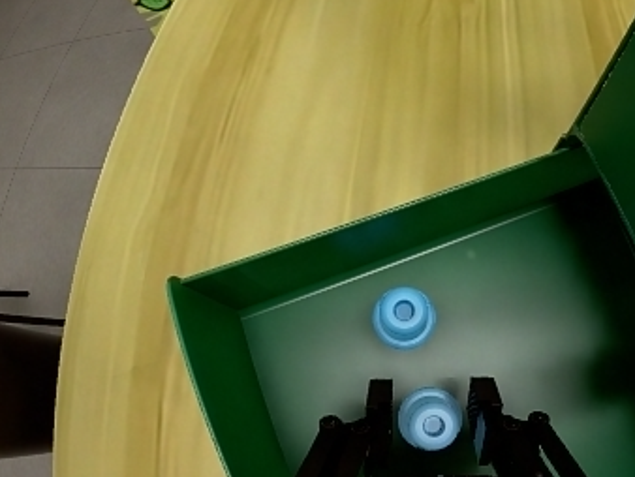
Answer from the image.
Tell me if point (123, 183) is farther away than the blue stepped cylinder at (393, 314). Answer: yes
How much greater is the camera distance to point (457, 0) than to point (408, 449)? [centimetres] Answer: around 17.2 centimeters
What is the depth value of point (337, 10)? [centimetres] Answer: around 36.4 centimeters
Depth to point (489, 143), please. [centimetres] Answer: around 29.7 centimeters
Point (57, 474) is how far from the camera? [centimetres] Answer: around 28.5 centimeters
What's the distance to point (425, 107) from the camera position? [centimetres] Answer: around 31.5 centimeters
